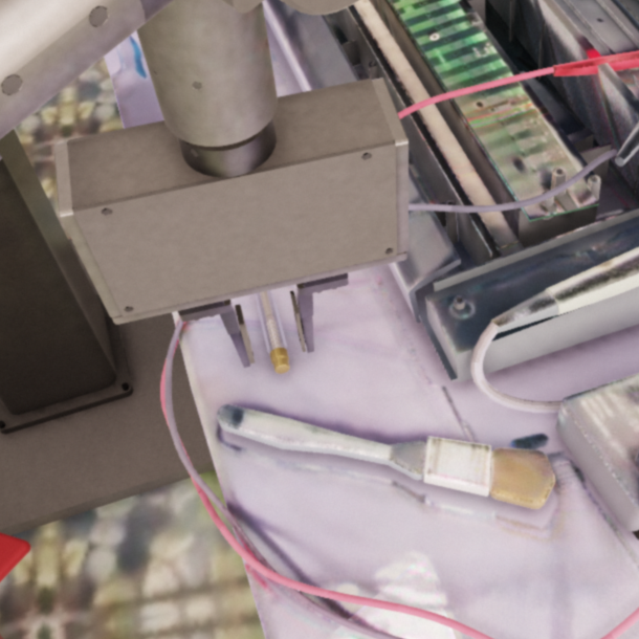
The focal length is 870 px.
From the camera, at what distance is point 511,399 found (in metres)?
0.48

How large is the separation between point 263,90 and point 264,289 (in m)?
0.12

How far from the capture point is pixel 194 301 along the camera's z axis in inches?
17.05

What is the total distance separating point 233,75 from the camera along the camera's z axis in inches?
12.90

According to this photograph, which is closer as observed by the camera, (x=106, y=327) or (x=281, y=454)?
(x=281, y=454)

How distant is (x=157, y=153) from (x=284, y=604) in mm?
231

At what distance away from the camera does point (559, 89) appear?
2.013 ft

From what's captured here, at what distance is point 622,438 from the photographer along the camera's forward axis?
0.44 meters

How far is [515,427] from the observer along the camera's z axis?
1.604ft

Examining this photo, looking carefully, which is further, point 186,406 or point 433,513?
point 186,406

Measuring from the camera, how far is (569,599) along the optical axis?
430mm

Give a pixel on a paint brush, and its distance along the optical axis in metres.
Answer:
(482, 475), 0.461 metres

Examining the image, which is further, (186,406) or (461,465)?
(186,406)

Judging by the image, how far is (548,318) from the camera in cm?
47.8

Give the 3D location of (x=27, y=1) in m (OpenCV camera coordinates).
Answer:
(-0.070, -0.077, 0.215)

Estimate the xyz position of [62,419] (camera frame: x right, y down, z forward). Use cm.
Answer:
(-36.9, 14.4, 126.6)

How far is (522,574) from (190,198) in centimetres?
25.0

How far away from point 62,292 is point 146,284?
0.73 meters
